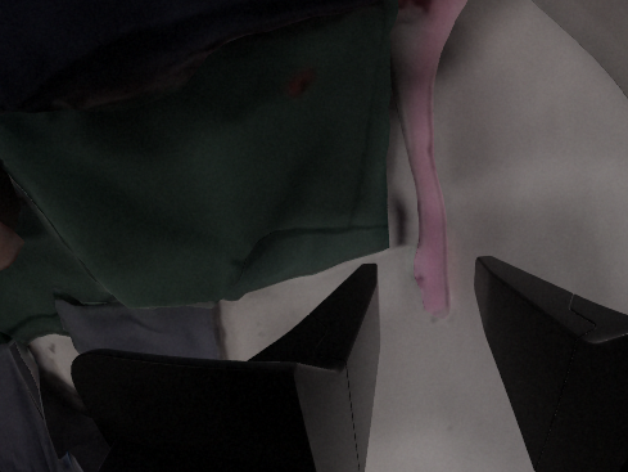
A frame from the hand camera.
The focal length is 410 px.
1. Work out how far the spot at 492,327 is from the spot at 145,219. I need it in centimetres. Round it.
10 centimetres
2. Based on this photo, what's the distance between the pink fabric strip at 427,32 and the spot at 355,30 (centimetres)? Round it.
3 centimetres
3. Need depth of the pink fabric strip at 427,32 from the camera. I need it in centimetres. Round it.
12 centimetres
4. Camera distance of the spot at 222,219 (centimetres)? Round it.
12 centimetres
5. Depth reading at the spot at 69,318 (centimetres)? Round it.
15 centimetres
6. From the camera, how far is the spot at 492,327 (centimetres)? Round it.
9 centimetres
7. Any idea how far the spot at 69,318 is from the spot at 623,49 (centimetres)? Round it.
24 centimetres
